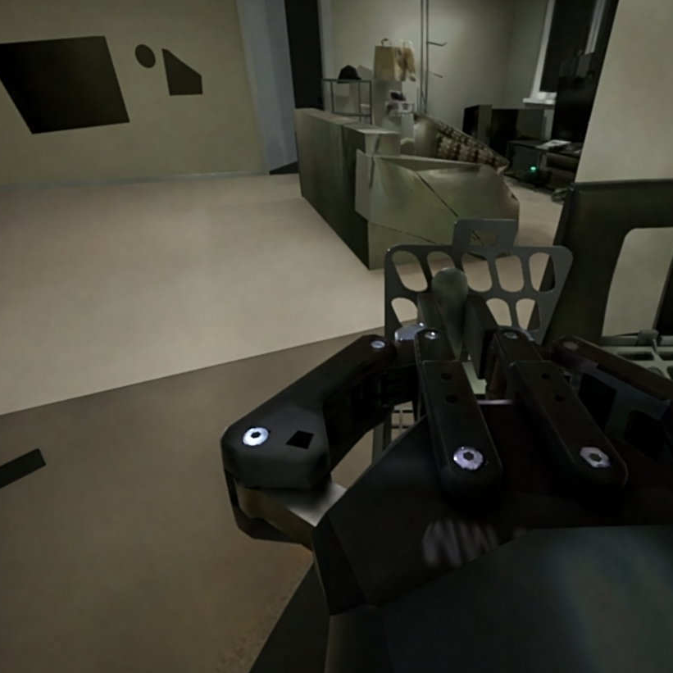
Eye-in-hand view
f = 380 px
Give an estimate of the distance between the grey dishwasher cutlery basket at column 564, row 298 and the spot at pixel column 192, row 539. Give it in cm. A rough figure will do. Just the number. 114
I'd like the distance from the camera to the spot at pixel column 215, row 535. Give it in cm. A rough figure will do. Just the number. 109
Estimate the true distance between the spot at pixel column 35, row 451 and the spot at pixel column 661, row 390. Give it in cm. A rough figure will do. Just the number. 163
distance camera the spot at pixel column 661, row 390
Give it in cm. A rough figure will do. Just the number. 9
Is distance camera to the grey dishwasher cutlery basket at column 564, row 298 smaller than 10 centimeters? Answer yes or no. no
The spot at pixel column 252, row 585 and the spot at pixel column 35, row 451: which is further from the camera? spot at pixel column 35, row 451
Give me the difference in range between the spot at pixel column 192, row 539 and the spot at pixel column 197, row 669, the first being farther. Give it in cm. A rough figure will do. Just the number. 21
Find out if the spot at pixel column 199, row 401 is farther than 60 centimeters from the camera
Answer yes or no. yes
